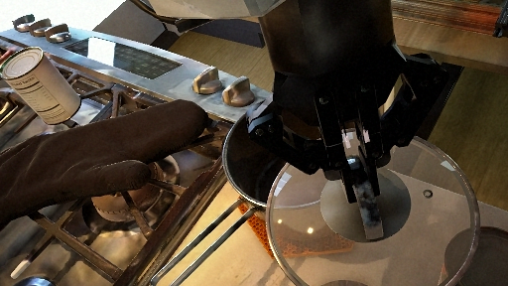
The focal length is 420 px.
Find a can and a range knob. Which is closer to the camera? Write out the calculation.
Can: pixel (56, 92), depth ≈ 68.8 cm
Range knob: pixel (38, 30), depth ≈ 97.0 cm
Comparison: 68.8 < 97.0
Answer: can
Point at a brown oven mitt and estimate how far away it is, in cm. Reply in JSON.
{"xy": [30, 175], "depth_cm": 59.7}
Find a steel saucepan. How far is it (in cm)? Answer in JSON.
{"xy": [251, 165], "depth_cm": 57.8}
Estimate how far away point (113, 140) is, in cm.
61.3
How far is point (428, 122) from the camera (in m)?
1.551
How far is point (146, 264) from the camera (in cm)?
53.8
